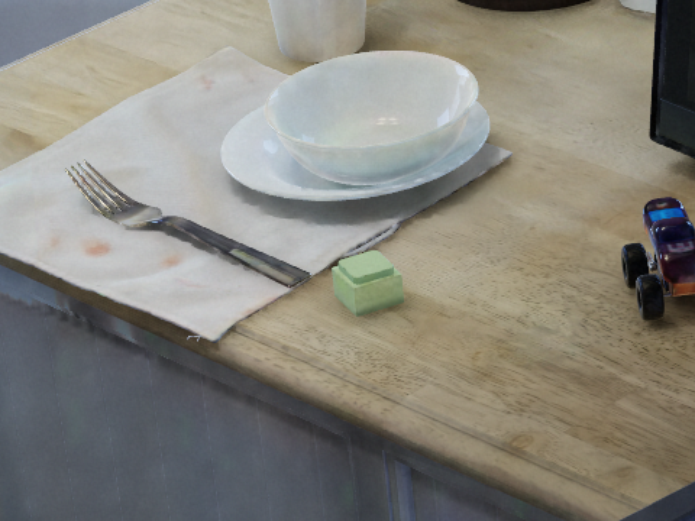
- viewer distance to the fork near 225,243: 2.21 meters
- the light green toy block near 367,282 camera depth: 2.13 meters
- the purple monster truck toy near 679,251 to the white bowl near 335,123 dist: 0.33 meters
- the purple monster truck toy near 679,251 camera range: 2.09 meters
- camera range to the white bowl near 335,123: 2.34 meters
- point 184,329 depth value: 2.16 meters
